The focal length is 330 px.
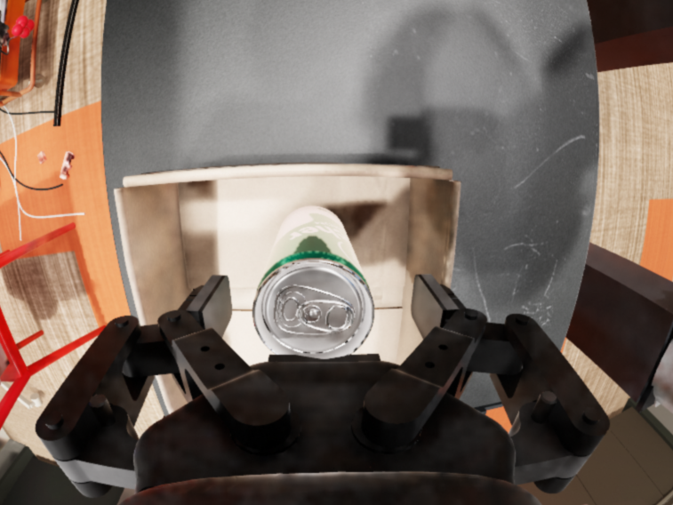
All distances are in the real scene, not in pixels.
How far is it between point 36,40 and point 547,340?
1.395m

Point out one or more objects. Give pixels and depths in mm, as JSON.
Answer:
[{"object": "green can", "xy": [308, 260], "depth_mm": 126}]

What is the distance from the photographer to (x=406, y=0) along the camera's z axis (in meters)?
0.208

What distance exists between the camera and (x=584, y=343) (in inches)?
16.84

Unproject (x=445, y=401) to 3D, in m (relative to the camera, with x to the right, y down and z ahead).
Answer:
(0.026, 0.035, 0.068)

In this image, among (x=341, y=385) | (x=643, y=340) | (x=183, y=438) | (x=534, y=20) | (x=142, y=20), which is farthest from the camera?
(x=643, y=340)

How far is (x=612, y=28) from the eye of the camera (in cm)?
27.6

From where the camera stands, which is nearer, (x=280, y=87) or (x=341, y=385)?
(x=341, y=385)

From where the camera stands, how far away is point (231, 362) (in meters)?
0.072

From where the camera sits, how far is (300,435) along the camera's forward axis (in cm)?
5.9

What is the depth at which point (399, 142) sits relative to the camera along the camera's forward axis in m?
0.245

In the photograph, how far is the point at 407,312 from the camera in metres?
0.262

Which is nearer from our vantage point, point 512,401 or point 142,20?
point 512,401

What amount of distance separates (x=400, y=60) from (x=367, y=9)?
5.1 centimetres

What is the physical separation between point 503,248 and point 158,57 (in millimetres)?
348

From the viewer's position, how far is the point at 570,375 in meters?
0.070

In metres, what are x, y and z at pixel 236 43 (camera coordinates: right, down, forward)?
(-0.076, -0.164, 0.210)

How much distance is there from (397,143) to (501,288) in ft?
0.570
